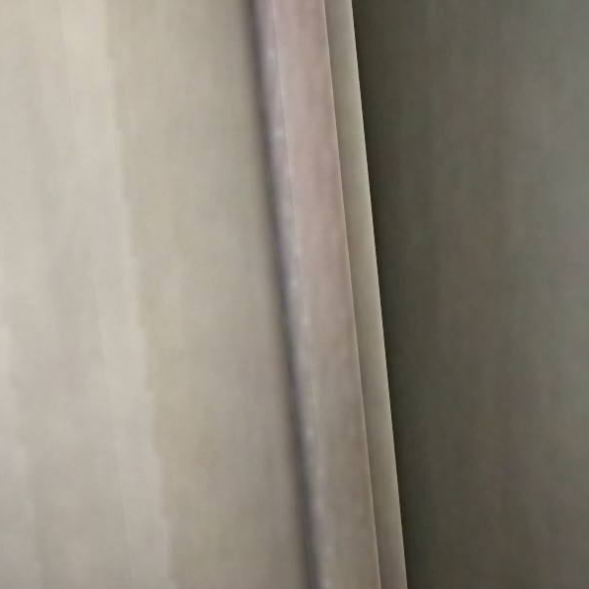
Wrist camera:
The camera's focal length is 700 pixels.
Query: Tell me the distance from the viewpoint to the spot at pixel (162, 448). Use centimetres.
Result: Close to 5.9 cm.
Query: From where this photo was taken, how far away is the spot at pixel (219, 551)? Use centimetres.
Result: It's about 5.9 cm away.
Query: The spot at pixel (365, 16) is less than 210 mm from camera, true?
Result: Yes
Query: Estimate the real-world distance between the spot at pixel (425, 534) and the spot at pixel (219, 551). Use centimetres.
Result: That's roughly 3.6 cm.
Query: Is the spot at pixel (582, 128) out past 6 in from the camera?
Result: No
